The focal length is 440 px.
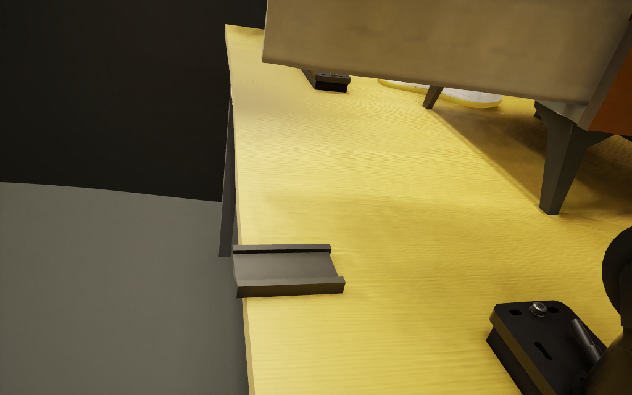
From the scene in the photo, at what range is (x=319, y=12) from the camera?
1.268 ft

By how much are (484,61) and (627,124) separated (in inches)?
7.17

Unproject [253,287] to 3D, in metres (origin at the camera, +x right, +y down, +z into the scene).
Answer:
(-0.047, 0.068, 0.332)

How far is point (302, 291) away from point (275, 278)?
23 millimetres

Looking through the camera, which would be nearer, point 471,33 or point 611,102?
point 471,33

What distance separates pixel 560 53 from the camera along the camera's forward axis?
44.1cm

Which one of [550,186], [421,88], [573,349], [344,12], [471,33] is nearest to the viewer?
[573,349]

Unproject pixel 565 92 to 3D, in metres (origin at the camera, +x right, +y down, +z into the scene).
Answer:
(0.265, -0.112, 0.466)

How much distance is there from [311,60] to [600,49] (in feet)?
0.971

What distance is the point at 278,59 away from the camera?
0.405m

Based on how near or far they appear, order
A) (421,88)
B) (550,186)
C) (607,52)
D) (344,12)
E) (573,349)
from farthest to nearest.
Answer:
(421,88), (550,186), (607,52), (344,12), (573,349)

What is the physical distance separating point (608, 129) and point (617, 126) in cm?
1.1

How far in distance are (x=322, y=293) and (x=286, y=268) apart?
0.036 metres

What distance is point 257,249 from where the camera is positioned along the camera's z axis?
0.369 m

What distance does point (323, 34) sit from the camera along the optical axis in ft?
1.303

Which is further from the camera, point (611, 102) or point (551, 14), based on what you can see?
point (611, 102)

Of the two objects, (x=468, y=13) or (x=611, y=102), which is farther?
(x=611, y=102)

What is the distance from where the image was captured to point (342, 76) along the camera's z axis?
0.813 metres

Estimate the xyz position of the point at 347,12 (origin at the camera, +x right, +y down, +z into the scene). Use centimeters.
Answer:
(2.8, -16.5, 39.1)

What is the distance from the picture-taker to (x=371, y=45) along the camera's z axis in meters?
0.409

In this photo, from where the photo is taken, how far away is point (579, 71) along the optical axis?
0.456 meters

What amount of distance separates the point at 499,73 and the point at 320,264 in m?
0.267

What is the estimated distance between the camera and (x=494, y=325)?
1.070ft
